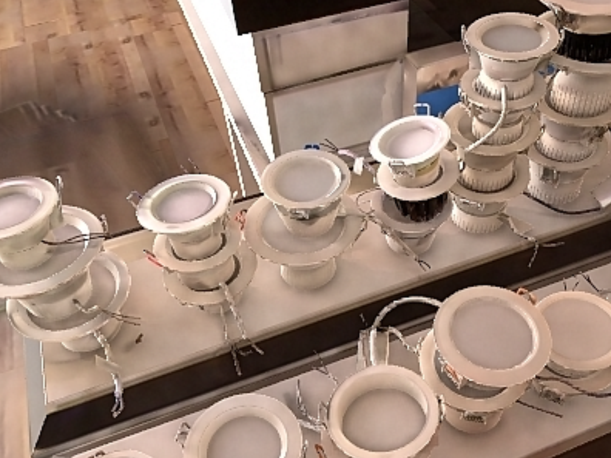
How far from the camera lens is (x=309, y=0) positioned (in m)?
0.751

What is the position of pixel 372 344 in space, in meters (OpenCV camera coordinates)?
(0.061, 0.106, 0.561)

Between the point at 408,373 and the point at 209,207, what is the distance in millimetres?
267

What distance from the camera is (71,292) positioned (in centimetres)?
63.7

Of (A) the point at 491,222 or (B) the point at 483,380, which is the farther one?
(A) the point at 491,222

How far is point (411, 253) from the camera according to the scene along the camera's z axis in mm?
712

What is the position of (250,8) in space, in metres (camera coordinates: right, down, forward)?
(-0.061, -0.248, 0.737)

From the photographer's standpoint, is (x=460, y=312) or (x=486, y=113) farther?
(x=486, y=113)

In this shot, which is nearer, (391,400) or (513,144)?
(391,400)

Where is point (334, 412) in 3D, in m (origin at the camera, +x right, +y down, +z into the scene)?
(0.022, 0.143, 0.478)

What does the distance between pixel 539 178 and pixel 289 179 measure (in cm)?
31.9

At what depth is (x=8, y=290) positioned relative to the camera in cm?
58.6

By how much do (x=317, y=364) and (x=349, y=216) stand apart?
6.61 inches

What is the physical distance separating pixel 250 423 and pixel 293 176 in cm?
27.1

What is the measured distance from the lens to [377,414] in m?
0.493

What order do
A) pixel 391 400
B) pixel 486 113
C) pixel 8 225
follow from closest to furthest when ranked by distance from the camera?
pixel 391 400, pixel 8 225, pixel 486 113

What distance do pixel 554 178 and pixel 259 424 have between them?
1.537 ft

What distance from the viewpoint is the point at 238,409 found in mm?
512

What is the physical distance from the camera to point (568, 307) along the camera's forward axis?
557mm

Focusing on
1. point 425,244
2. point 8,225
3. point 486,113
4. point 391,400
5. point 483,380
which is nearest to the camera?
point 483,380

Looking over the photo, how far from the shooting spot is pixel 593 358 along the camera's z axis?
1.702 ft

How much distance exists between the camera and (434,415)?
46.0 cm

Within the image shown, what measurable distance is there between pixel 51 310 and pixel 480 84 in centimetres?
49.2
